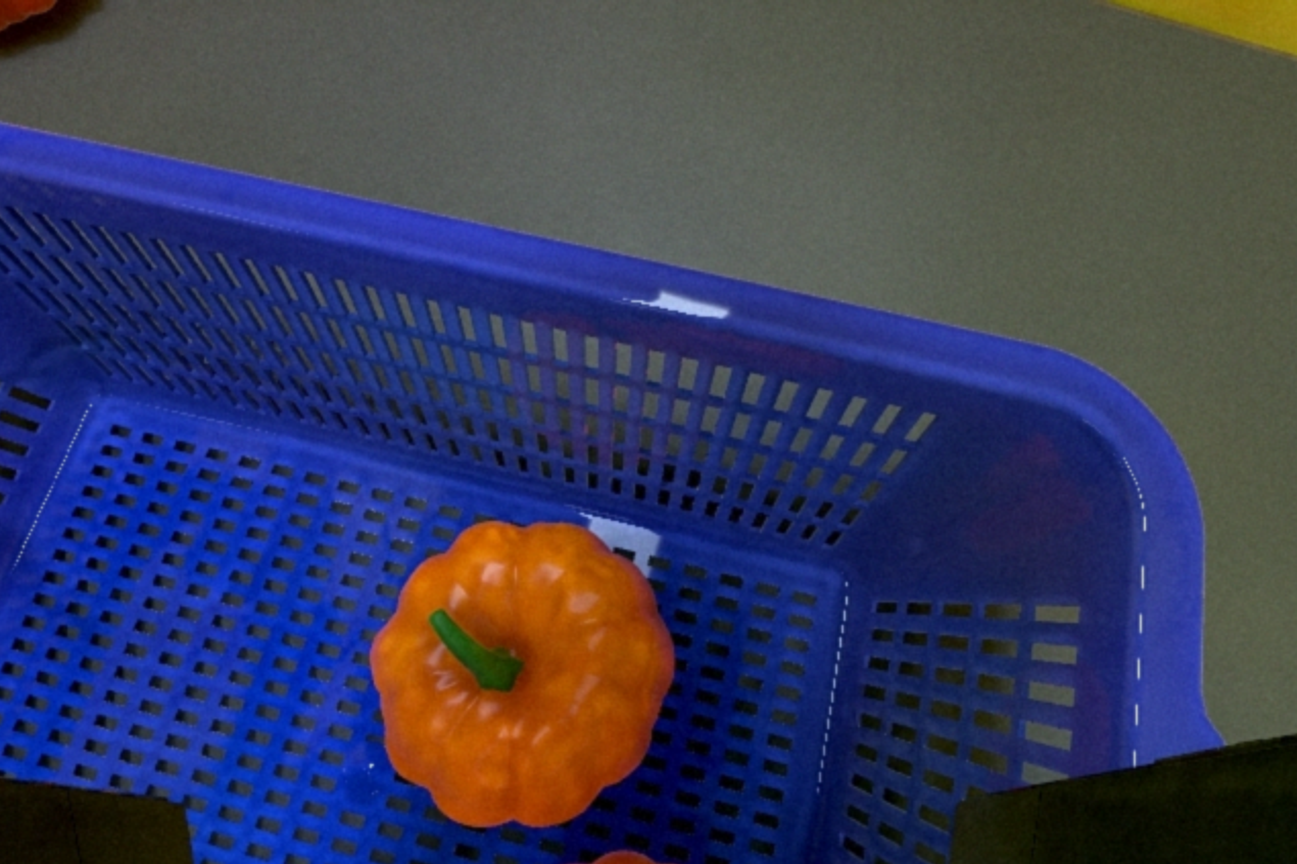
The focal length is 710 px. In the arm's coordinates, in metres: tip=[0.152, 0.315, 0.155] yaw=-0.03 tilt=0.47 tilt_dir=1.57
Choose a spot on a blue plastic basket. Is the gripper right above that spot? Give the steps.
Blue plastic basket: at (1103, 534)
Going straight down, the gripper lands at: (610, 709)
Error right in the image ≈ 0.099 m
Error up in the image ≈ 0.036 m
Image right, in the arm's axes = (cos(yaw), sin(yaw)) = (cos(-0.03), sin(-0.03)) = (1.000, -0.030)
Image up, in the arm's axes = (-sin(yaw), cos(yaw)) = (0.030, 1.000)
Move = error right * image right + error up * image up = 0.099 * (1.000, -0.030) + 0.036 * (0.030, 1.000) = (0.100, 0.033) m
Target = tip + move = (0.152, 0.315) + (0.100, 0.033) = (0.252, 0.348) m
Distance to move = sqrt(0.100^2 + 0.033^2) = 0.105 m
Lined up (within 0.02 m)? 0.105 >= 0.02, so no
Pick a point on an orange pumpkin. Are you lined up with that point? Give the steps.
Orange pumpkin: at (532, 617)
Going straight down, the gripper lands at: (610, 709)
Error right in the image ≈ -0.021 m
Error up in the image ≈ 0.022 m
Image right, in the arm's axes = (cos(yaw), sin(yaw)) = (cos(-0.03), sin(-0.03)) = (1.000, -0.030)
Image up, in the arm's axes = (-sin(yaw), cos(yaw)) = (0.030, 1.000)
Move = error right * image right + error up * image up = -0.021 * (1.000, -0.030) + 0.022 * (0.030, 1.000) = (-0.020, 0.023) m
Target = tip + move = (0.152, 0.315) + (-0.020, 0.023) = (0.132, 0.338) m
Distance to move = sqrt((-0.020)^2 + 0.023^2) = 0.030 m
Lined up (within 0.02 m)? 0.030 >= 0.02, so no
